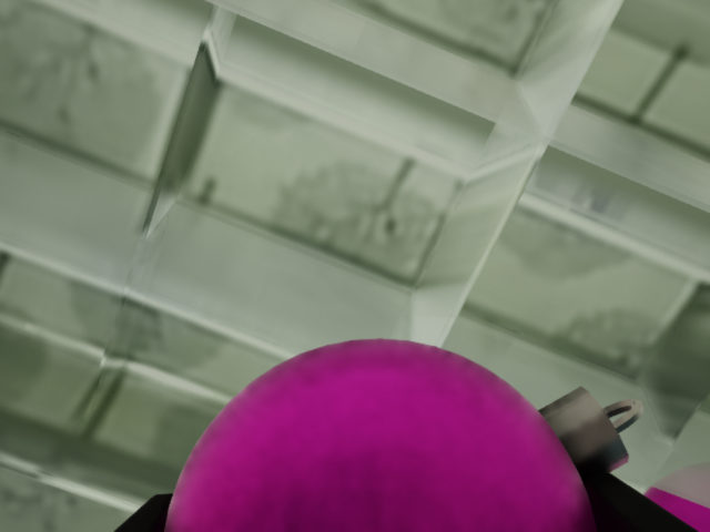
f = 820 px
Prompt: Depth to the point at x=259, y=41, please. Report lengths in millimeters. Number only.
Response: 205

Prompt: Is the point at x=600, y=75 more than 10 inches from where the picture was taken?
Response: nope

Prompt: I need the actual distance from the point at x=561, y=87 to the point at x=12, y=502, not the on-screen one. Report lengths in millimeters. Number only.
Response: 195

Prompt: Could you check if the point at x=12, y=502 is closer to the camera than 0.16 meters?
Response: nope

